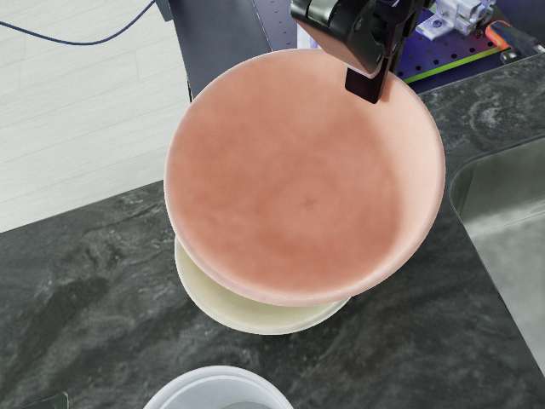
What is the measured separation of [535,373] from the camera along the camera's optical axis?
328 mm

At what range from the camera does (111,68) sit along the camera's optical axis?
73.61 inches

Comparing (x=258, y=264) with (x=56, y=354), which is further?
(x=56, y=354)

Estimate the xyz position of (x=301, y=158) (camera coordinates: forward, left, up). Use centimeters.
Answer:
(31.9, -2.0, 3.1)

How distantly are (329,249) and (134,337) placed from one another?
0.21 metres

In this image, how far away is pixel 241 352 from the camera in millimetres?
376

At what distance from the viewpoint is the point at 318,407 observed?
0.35 meters

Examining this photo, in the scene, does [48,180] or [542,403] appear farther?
[48,180]

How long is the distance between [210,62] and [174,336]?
0.46 m

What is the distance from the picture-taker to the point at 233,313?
0.35m

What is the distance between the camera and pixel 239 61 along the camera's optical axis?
2.291ft

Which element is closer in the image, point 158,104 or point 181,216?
point 181,216

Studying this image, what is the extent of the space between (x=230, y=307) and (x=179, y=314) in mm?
65

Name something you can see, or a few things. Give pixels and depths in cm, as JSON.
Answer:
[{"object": "pink bowl", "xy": [252, 165], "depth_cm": 31.5}]

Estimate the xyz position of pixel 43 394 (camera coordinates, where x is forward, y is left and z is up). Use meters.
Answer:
(0.393, 0.195, -0.162)

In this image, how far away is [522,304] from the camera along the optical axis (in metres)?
0.48

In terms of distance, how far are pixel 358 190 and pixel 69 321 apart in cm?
29.1

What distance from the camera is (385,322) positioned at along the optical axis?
364mm
